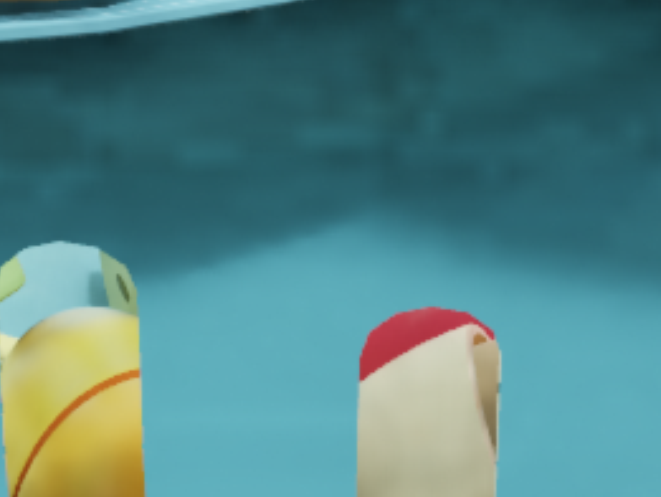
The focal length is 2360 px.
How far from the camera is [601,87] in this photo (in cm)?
20.1

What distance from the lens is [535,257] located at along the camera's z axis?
20.9 centimetres

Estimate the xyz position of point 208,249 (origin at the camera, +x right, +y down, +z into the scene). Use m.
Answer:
(-0.011, 0.000, 0.208)

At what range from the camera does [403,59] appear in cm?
19.9

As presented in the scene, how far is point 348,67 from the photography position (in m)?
0.199

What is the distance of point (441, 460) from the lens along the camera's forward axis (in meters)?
0.238

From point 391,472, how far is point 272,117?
53 mm

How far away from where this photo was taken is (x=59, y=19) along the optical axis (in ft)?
0.592

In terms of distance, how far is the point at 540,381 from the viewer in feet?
0.710

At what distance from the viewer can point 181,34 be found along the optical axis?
0.646ft

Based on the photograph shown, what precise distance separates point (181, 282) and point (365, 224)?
1.7 centimetres

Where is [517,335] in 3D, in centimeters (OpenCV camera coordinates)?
(1.7, 0.8, 21.4)

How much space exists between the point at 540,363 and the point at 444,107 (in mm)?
28

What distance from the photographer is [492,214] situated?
207 millimetres

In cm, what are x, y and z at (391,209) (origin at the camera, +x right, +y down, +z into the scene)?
(0.5, -0.3, 20.6)
